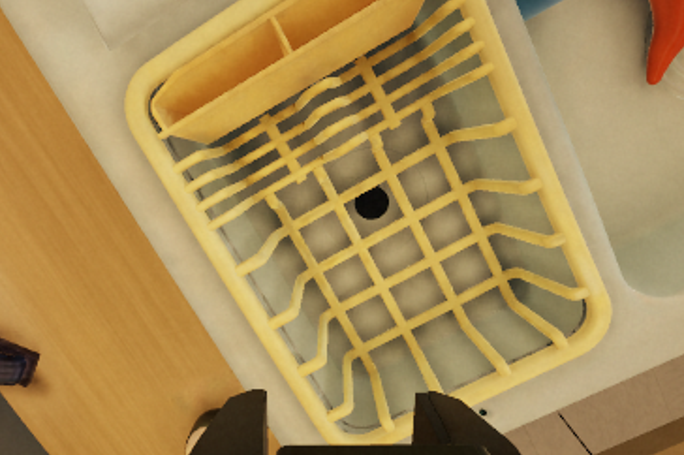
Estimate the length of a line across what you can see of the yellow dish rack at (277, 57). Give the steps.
Physical size: about 13.2 cm
Edges: (214, 266), (529, 109)
Size in pixels = sqrt((529 - 214)^2 + (266 - 109)^2) = 352 px
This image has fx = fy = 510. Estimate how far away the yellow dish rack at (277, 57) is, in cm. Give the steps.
Distance = focal length * physical size / size in pixels = 510 * 13.2 / 352 = 19.1 cm
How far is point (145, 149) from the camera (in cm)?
18.9
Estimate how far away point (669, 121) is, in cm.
24.6
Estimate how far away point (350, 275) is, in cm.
26.4
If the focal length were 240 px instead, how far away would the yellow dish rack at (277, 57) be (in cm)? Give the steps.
Distance = focal length * physical size / size in pixels = 240 * 13.2 / 352 = 9.0 cm
